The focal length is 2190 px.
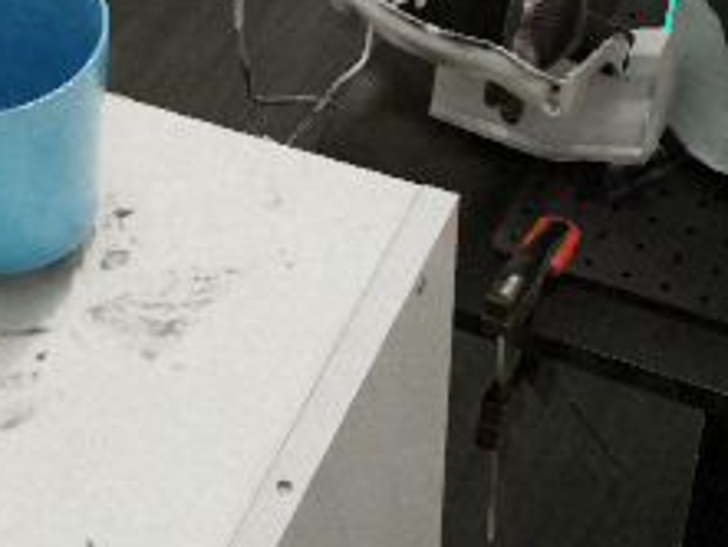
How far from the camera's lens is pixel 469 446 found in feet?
7.86

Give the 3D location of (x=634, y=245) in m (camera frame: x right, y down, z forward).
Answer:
(0.171, -0.018, 1.376)

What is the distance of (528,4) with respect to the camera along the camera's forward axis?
1.25 meters

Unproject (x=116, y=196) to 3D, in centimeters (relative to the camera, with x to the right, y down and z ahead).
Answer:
(-8.1, -2.5, 72.8)

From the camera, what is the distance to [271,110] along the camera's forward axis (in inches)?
107.82

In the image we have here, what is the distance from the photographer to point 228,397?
673mm

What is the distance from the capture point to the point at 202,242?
71.5 cm

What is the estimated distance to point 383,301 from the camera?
69.6cm

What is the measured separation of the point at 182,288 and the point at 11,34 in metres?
0.10

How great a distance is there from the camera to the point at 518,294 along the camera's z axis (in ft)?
4.29

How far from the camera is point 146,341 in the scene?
0.69 meters

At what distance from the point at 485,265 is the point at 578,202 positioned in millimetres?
75
